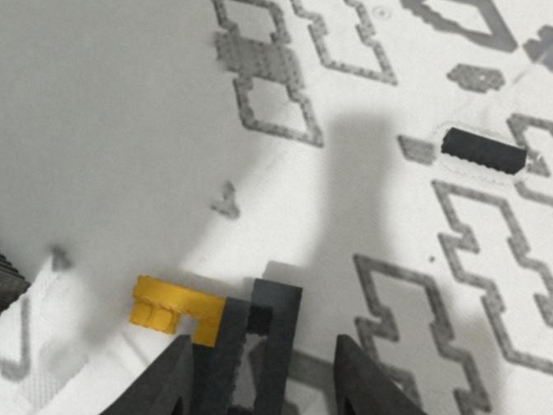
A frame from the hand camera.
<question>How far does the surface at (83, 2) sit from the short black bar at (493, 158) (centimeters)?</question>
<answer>Around 19.2 centimetres, point to point.</answer>
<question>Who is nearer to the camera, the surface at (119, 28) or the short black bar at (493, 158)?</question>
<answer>Looks like the short black bar at (493, 158).</answer>
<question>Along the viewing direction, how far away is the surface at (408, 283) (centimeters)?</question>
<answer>It's about 14.0 centimetres away.</answer>
